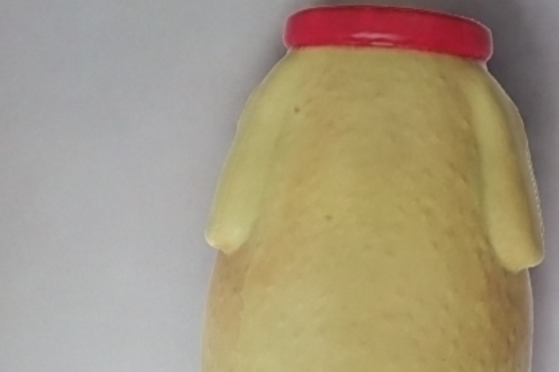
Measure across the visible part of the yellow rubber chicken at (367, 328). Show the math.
Real size ≈ 7.8 cm
Edges: (203, 322), (531, 335)
Size in pixels = √((531 - 203)² + (335 - 322)²) = 328 px
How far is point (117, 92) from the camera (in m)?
0.24
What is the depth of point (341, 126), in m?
0.19
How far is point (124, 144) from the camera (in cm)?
24.4
